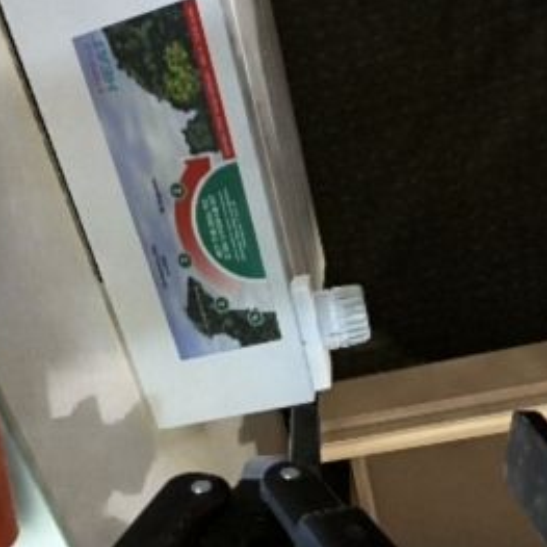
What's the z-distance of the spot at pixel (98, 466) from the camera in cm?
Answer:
33.4
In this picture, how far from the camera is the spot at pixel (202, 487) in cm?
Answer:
11.1
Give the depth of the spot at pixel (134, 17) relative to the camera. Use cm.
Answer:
36.7
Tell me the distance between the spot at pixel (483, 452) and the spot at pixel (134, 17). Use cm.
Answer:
51.4
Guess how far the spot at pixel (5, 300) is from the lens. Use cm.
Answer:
29.7
